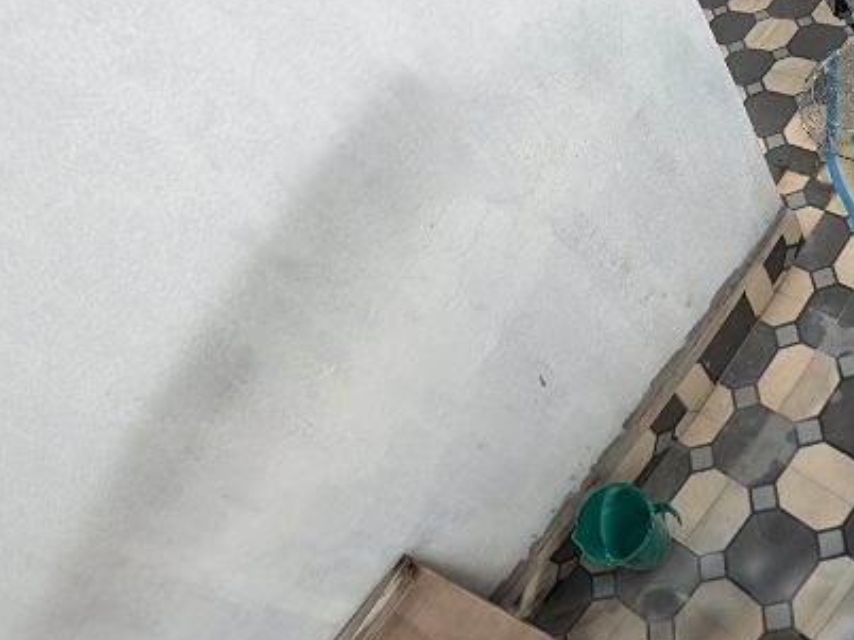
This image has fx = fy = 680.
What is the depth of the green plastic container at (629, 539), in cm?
113.1
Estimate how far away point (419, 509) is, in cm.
97.2
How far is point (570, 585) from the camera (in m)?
1.268
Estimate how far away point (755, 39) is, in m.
1.681
